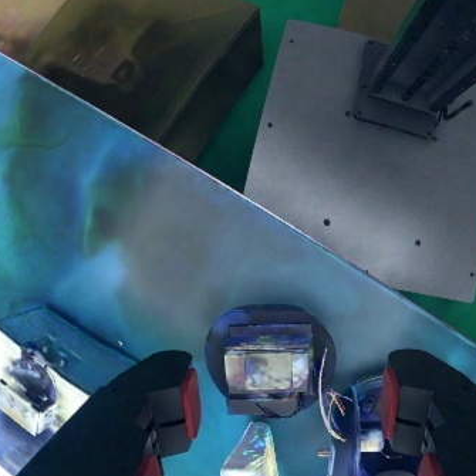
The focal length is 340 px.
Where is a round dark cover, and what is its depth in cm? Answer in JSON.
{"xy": [246, 343], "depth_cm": 22.1}
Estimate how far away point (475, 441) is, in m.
0.086
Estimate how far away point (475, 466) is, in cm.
7.4
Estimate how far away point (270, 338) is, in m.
0.230
